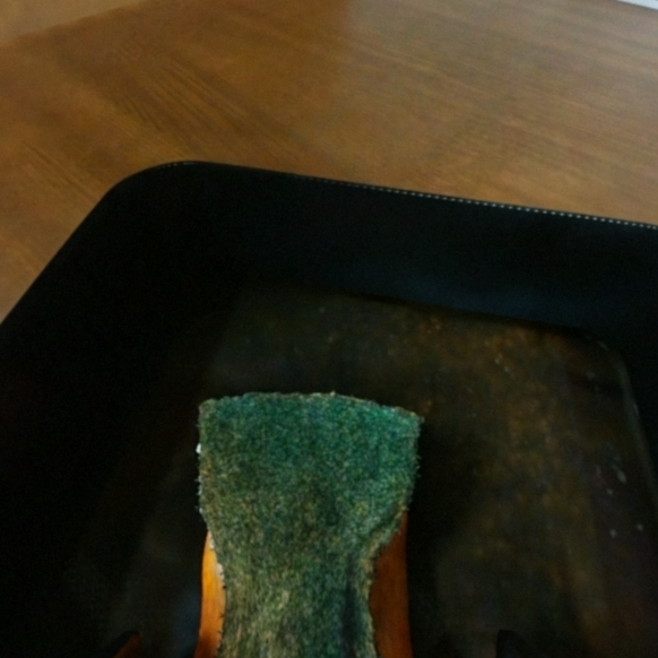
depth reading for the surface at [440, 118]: 242 millimeters
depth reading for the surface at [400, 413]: 96 millimeters
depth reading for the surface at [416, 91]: 261 millimeters
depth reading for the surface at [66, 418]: 108 millimeters
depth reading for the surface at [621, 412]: 131 millimeters
